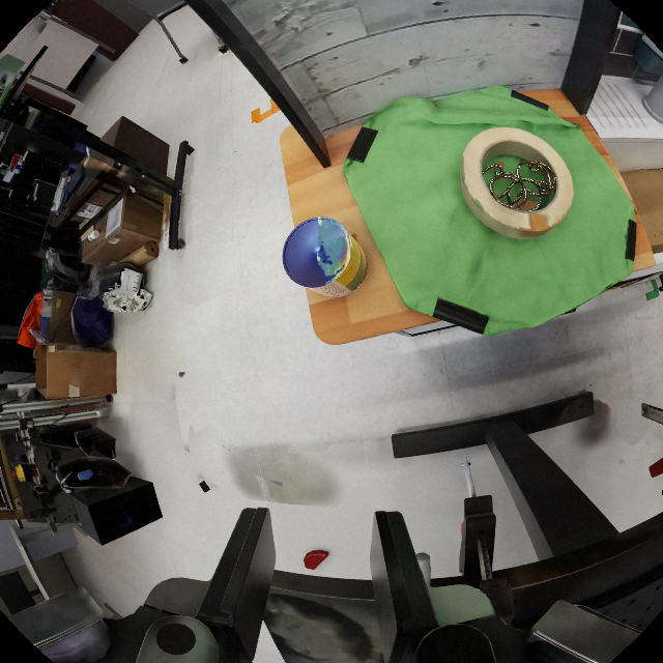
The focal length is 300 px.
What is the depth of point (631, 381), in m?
0.572
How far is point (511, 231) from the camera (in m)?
0.220
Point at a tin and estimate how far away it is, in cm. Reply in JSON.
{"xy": [325, 239], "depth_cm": 24.5}
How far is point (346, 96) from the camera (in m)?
0.251
